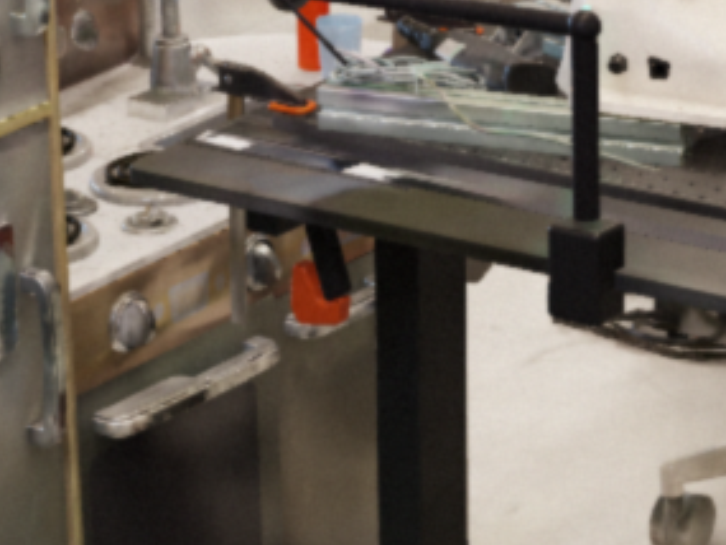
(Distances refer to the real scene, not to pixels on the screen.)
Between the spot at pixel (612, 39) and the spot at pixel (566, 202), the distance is 16 cm.
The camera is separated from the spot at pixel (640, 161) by 390 cm.
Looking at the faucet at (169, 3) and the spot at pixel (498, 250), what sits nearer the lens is the spot at pixel (498, 250).
